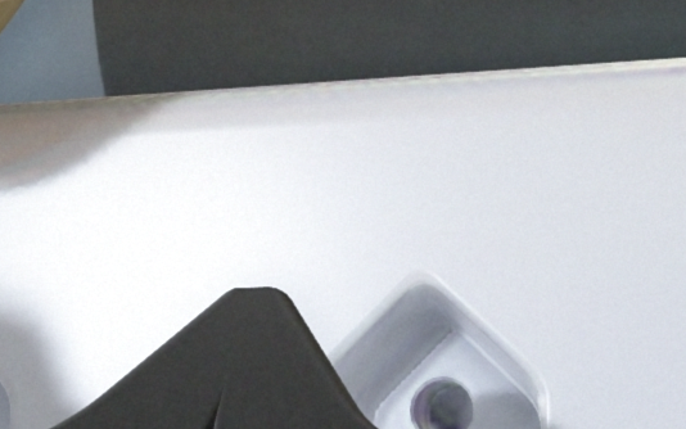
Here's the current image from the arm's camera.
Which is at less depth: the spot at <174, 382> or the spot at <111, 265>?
The spot at <174, 382>, it seems.
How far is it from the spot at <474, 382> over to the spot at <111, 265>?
I'd say 1.3 inches.
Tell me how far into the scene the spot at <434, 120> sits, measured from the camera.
Around 5.2 inches.
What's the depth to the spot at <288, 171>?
The spot at <288, 171> sits about 5.3 inches away.
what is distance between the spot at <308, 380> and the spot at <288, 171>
2.0 inches or so.
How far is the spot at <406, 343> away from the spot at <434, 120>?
Roughly 0.8 inches.
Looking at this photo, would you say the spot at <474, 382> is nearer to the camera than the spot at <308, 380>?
No.
